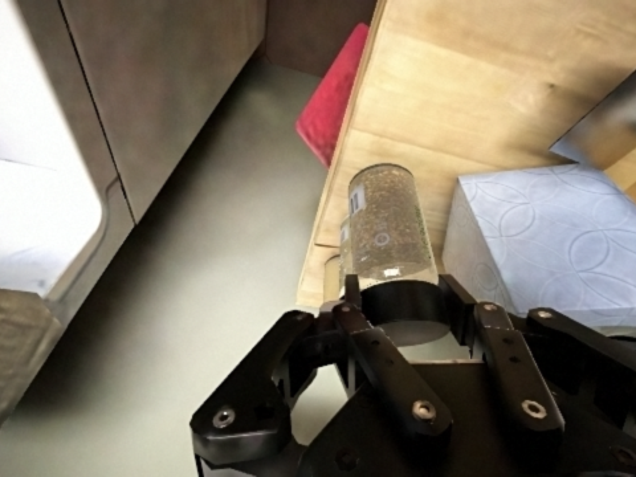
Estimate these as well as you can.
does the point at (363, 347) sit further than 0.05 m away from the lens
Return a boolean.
True
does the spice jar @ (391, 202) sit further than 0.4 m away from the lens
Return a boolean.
False
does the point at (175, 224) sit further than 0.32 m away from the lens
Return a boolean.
True
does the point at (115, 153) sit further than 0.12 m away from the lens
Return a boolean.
True
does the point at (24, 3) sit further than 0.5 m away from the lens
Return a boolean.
False
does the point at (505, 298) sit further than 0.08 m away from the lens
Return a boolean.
True
